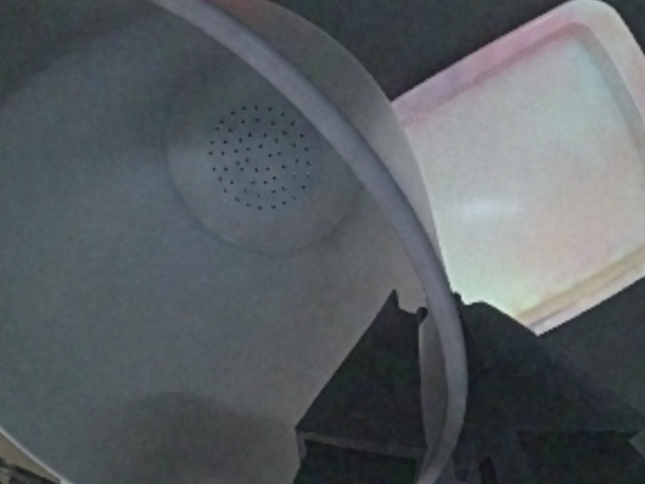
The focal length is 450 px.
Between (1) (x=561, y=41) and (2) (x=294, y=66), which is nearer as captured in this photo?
(2) (x=294, y=66)

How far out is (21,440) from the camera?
0.10 metres

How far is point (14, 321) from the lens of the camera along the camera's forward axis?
0.11 meters

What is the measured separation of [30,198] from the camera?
0.382ft

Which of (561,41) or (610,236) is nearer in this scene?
(561,41)

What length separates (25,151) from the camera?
10.8 cm

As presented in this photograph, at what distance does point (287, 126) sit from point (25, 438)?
12.8 cm

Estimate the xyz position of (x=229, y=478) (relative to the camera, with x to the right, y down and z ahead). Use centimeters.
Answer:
(-2.6, 6.3, 10.9)

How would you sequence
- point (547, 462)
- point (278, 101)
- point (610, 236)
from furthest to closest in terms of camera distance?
1. point (610, 236)
2. point (278, 101)
3. point (547, 462)

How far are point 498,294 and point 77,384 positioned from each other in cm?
20.2

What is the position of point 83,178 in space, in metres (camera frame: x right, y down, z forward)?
(-0.081, -0.019, 0.137)

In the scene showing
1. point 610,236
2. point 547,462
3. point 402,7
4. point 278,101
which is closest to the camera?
point 547,462

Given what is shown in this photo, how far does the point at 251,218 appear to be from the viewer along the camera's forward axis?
0.17m

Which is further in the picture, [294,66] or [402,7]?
[402,7]

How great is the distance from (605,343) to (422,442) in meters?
0.26

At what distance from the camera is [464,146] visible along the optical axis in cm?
19.6

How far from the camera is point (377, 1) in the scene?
174 mm

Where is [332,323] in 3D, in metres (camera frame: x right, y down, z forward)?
(0.003, 0.026, 0.142)

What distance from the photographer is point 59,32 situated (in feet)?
0.27

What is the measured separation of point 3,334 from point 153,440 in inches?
2.04

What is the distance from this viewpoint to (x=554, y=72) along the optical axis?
171mm

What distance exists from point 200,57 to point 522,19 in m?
0.14

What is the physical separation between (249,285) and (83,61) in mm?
97
